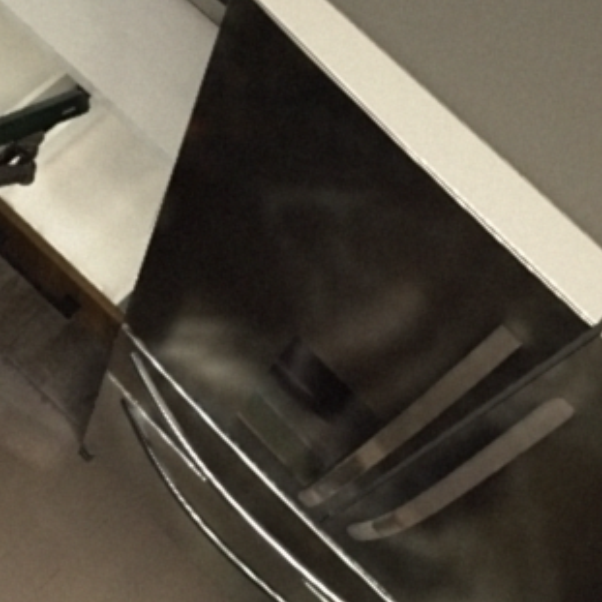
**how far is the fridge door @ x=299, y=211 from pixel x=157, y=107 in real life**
3.0 feet

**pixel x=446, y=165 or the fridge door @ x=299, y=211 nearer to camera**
Pixel x=446, y=165

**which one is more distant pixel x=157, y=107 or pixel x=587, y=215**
Pixel x=157, y=107

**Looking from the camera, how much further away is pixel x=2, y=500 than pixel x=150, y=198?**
1.4 feet

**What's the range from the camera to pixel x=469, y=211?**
3.4 feet

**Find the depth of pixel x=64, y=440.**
8.8 feet

